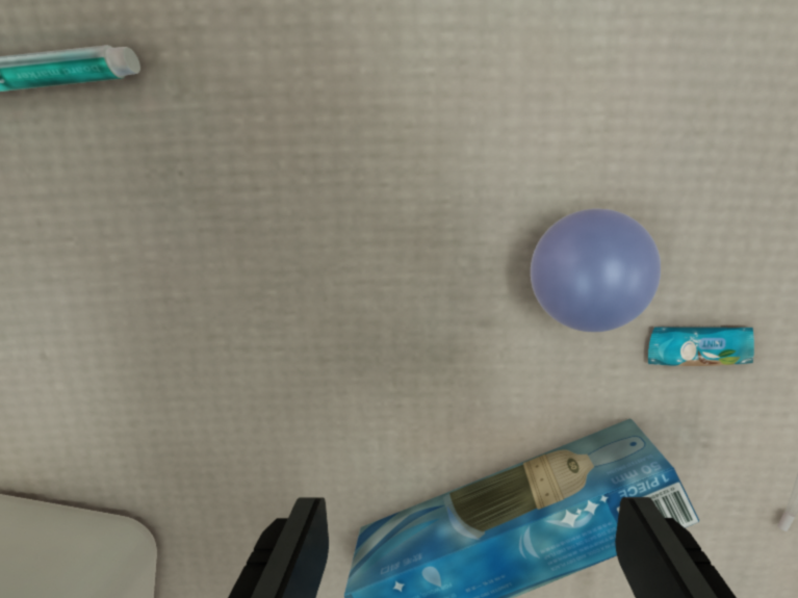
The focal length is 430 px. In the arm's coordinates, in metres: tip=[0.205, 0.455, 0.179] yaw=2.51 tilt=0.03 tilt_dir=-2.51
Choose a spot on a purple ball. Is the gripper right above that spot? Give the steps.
Purple ball: at (591, 258)
Spot straight below the gripper: (455, 348)
Offset right in the picture ~ 0.059 m
Offset up in the picture ~ 0.064 m
Picture right, in the arm's axes = (cos(yaw), sin(yaw)) = (cos(2.51), sin(2.51)) = (-0.807, 0.590)
Picture up, in the arm's axes = (-sin(yaw), cos(yaw)) = (-0.590, -0.807)
Move = offset right * picture right + offset up * picture up = 0.059 * (-0.807, 0.590) + 0.064 * (-0.590, -0.807) = (-0.085, -0.017) m
Target = tip + move = (0.205, 0.455) + (-0.085, -0.017) = (0.120, 0.438) m
Length of the move = sqrt((-0.085)**2 + (-0.017)**2) = 0.087 m
Lined up (within 0.02 m)? 0.087 >= 0.02, so no
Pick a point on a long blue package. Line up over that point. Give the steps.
Long blue package: at (405, 570)
Spot straight below the gripper: (455, 348)
Offset right in the picture ~ -0.030 m
Offset up in the picture ~ -0.115 m
Picture right, in the arm's axes = (cos(yaw), sin(yaw)) = (cos(2.51), sin(2.51)) = (-0.807, 0.590)
Picture up, in the arm's axes = (-sin(yaw), cos(yaw)) = (-0.590, -0.807)
Move = offset right * picture right + offset up * picture up = -0.030 * (-0.807, 0.590) + (-0.115) * (-0.590, -0.807) = (0.092, 0.075) m
Target = tip + move = (0.205, 0.455) + (0.092, 0.075) = (0.297, 0.530) m
Length of the move = sqrt(0.092**2 + 0.075**2) = 0.119 m
Lined up already (within 0.02 m)? 0.119 >= 0.02, so no
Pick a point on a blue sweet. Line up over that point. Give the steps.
Blue sweet: at (675, 341)
Spot straight below the gripper: (455, 348)
Offset right in the picture ~ 0.133 m
Offset up in the picture ~ 0.007 m
Picture right, in the arm's axes = (cos(yaw), sin(yaw)) = (cos(2.51), sin(2.51)) = (-0.807, 0.590)
Picture up, in the arm's axes = (-sin(yaw), cos(yaw)) = (-0.590, -0.807)
Move = offset right * picture right + offset up * picture up = 0.133 * (-0.807, 0.590) + 0.007 * (-0.590, -0.807) = (-0.111, 0.073) m
Target = tip + move = (0.205, 0.455) + (-0.111, 0.073) = (0.094, 0.528) m
Length of the move = sqrt((-0.111)**2 + 0.073**2) = 0.133 m
Lined up already (within 0.02 m)? 0.133 >= 0.02, so no
